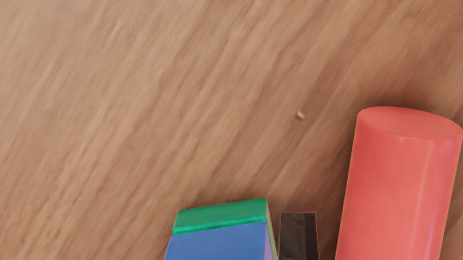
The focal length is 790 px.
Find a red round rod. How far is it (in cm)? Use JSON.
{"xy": [402, 227], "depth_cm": 21.6}
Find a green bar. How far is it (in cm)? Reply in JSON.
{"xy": [243, 210], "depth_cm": 23.9}
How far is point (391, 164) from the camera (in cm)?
21.3
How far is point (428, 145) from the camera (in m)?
0.210
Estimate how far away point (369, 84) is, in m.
0.237
